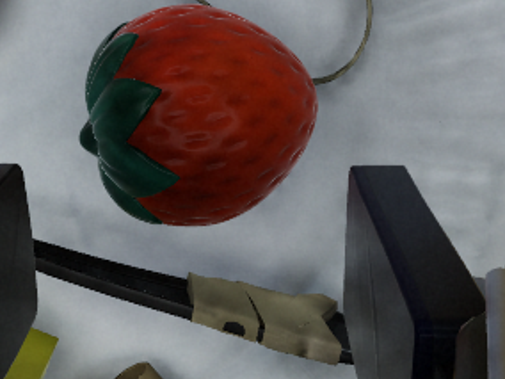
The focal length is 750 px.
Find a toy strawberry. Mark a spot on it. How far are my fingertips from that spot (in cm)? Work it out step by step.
Where the fingertips would meet: pixel (190, 231), depth ≈ 9.8 cm
Toy strawberry: pixel (192, 120), depth ≈ 12.2 cm
Forward = object depth - fingertip depth = 12.2 - 9.8 = 2.4 cm
Right of the fingertips ≈ -0.1 cm
Down from the fingertips ≈ -1.6 cm
Straight-line distance = sqrt(forward^2 + right^2 + down^2) = sqrt(2.4^2 + (-0.1)^2 + (-1.6)^2) = 2.9 cm
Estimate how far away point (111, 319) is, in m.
0.178
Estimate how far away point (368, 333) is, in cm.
7.9
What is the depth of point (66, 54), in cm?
15.9
